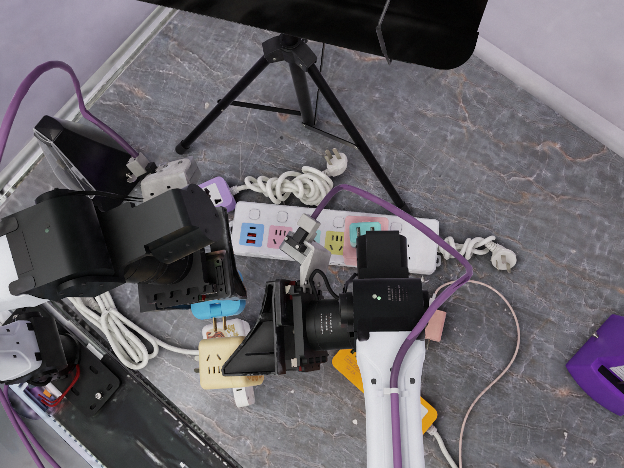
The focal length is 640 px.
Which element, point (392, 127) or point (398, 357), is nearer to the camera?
point (398, 357)

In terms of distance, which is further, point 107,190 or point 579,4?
point 107,190

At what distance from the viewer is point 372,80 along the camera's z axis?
1.02 meters

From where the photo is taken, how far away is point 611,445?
878 millimetres

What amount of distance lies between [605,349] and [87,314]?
28.29 inches

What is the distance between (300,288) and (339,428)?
0.998 feet

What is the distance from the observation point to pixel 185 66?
104.8 cm

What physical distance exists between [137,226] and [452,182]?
21.98 inches

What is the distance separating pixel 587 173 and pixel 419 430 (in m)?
0.58

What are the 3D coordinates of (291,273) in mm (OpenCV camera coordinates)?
(-30, 59, 963)

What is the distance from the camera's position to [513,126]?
98.3 cm

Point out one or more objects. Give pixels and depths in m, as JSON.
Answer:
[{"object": "thin pink cable", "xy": [501, 375], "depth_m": 0.903}, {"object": "purple power strip", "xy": [224, 198], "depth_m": 0.963}, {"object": "black music stand", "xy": [418, 27], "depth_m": 0.553}, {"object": "coiled white cable", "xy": [119, 335], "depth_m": 0.931}]

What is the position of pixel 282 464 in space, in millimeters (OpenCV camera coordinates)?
(-42, 324, 907)

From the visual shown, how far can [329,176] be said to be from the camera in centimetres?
96.7

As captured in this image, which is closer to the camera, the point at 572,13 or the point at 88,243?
the point at 88,243

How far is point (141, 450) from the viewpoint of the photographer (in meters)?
0.92

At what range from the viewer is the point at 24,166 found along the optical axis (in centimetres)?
104.9

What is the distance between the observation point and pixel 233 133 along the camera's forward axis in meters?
1.02
